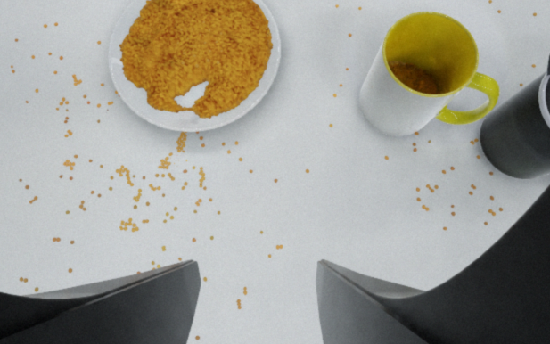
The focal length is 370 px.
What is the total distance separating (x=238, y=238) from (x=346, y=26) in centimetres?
27.2

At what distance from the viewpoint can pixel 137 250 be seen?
373mm

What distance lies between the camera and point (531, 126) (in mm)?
315

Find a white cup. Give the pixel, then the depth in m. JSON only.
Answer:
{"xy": [401, 105], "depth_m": 0.333}

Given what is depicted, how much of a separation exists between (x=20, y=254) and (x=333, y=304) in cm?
39.5

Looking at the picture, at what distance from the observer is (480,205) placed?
382 millimetres

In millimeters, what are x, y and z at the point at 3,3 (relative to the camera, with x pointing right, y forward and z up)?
(-319, 441, 198)

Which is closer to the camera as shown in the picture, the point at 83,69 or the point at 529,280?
the point at 529,280

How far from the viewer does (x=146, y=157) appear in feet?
1.301

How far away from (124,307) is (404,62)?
0.396m

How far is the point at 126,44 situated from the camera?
412mm

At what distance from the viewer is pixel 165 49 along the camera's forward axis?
0.411 meters

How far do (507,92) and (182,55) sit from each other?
1.196 feet

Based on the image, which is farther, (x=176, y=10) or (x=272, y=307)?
(x=176, y=10)

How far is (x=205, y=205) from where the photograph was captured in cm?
38.4

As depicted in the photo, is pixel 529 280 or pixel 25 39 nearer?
pixel 529 280

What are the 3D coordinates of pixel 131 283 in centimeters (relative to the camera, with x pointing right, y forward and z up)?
(-2.9, 7.5, -2.3)

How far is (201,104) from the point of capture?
1.311 ft
